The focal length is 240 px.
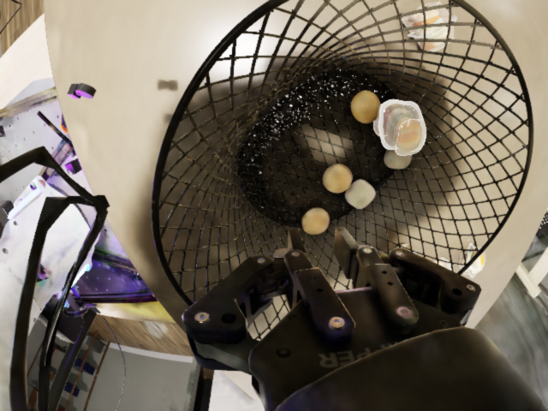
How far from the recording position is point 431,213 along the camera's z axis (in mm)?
208

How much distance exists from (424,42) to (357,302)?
116 millimetres

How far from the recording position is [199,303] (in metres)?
0.08

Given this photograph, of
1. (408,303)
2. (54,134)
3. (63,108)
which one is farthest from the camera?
(54,134)

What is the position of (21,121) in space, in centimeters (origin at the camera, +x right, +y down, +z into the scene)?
(-42.2, -14.1, 21.5)

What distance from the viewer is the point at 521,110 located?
0.14 metres

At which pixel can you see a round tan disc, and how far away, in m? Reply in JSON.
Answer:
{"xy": [333, 176], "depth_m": 0.175}

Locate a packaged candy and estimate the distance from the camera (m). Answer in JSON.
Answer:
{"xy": [398, 135], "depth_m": 0.133}

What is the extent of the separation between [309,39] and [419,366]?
176 millimetres

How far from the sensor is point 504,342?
40.9 centimetres

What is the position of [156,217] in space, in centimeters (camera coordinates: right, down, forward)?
(-4.3, 0.4, 8.0)

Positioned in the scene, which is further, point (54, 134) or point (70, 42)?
point (54, 134)

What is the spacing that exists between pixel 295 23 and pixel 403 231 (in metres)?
0.21

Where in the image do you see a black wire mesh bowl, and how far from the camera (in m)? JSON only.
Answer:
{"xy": [155, 211], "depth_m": 0.079}

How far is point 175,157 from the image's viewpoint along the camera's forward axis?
18.0cm

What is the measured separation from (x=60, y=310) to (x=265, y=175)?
0.557ft

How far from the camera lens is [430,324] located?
6.8cm

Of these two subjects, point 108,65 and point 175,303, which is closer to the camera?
point 108,65

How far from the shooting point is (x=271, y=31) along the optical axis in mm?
130

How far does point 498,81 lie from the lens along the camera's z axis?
0.426 ft
